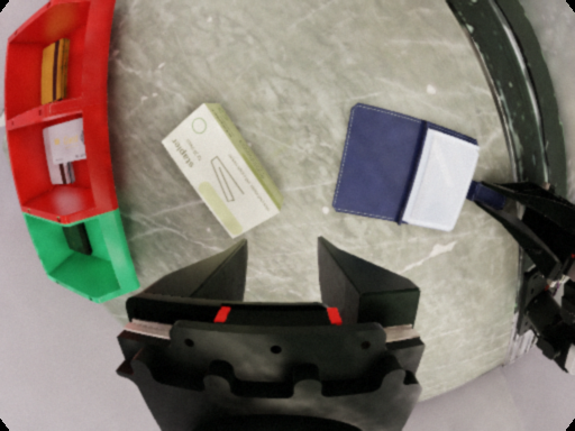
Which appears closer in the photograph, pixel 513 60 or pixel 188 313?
pixel 188 313

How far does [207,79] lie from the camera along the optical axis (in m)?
0.196

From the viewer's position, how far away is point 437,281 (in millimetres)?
266

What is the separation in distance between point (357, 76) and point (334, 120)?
0.153 ft

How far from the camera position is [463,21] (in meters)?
0.138

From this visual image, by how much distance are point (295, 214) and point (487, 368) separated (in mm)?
643

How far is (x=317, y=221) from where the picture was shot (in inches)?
9.73

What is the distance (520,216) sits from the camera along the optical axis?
214mm

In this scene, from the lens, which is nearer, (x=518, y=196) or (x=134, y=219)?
(x=518, y=196)

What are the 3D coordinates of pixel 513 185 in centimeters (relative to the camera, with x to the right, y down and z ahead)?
(25.5, -3.4, 18.7)

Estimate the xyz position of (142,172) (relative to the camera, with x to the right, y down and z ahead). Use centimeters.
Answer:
(-16.8, -5.0, 24.3)

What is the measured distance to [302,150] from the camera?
0.716 feet

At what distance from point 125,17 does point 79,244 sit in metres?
0.330

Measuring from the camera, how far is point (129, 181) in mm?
250

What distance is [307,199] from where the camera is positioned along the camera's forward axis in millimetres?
238

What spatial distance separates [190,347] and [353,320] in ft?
0.160
